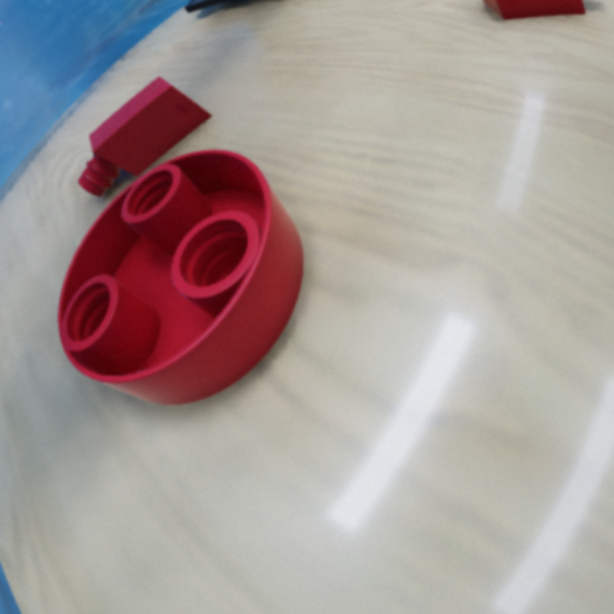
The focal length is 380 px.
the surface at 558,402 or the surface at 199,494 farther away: The surface at 199,494
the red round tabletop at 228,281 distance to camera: 10.6cm
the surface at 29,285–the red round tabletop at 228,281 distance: 19.9cm
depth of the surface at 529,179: 11.9cm
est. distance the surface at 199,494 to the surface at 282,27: 32.1cm
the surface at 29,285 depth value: 21.3cm
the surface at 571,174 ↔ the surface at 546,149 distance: 1.5cm
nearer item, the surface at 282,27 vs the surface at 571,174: The surface at 571,174
